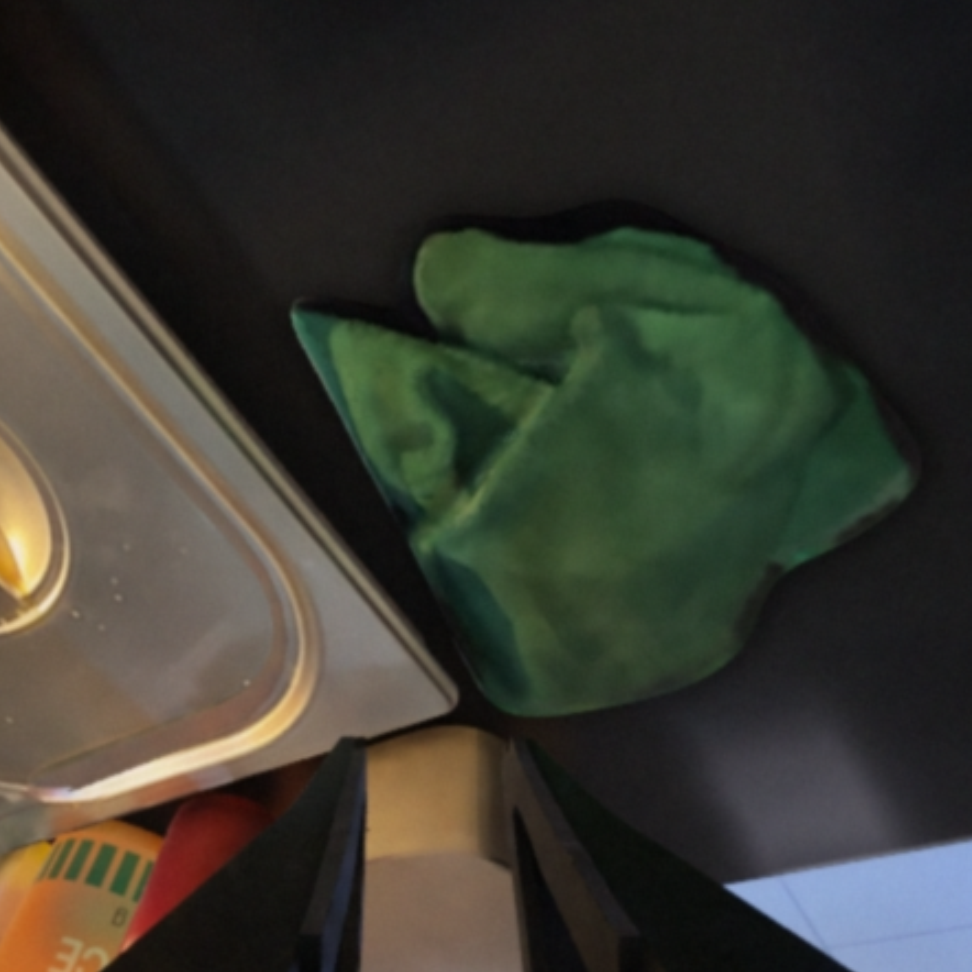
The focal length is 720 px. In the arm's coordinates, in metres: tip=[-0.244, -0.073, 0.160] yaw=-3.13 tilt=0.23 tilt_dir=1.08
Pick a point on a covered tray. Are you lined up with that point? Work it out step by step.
Covered tray: at (172, 735)
Going straight down, the gripper lands at: (456, 484)
Gap right in the picture ≈ -0.110 m
Gap up in the picture ≈ -0.123 m
Picture right, in the arm's axes = (cos(yaw), sin(yaw)) = (cos(-3.13), sin(-3.13)) = (-1.000, -0.012)
Picture up, in the arm's axes = (-sin(yaw), cos(yaw)) = (0.012, -1.000)
Move = gap right · picture right + gap up · picture up = -0.110 · (-1.000, -0.012) + (-0.123) · (0.012, -1.000) = (0.109, 0.124) m
New position = tip + move = (-0.244, -0.073) + (0.109, 0.124) = (-0.135, 0.051) m
Distance to move = √(0.109² + 0.124²) = 0.165 m
Lined up (within 0.02 m)? 0.165 ≥ 0.02, so no
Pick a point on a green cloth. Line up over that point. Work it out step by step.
Green cloth: at (579, 410)
Going straight down, the gripper lands at: (456, 484)
Gap right in the picture ≈ 0.034 m
Gap up in the picture ≈ 0.029 m
Picture right, in the arm's axes = (cos(yaw), sin(yaw)) = (cos(-3.13), sin(-3.13)) = (-1.000, -0.012)
Picture up, in the arm's axes = (-sin(yaw), cos(yaw)) = (0.012, -1.000)
Move = gap right · picture right + gap up · picture up = 0.034 · (-1.000, -0.012) + 0.029 · (0.012, -1.000) = (-0.034, -0.029) m
New position = tip + move = (-0.244, -0.073) + (-0.034, -0.029) = (-0.278, -0.102) m
Distance to move = √((-0.034)² + (-0.029)²) = 0.045 m
Lined up to begin with (within 0.02 m)? 0.045 ≥ 0.02, so no
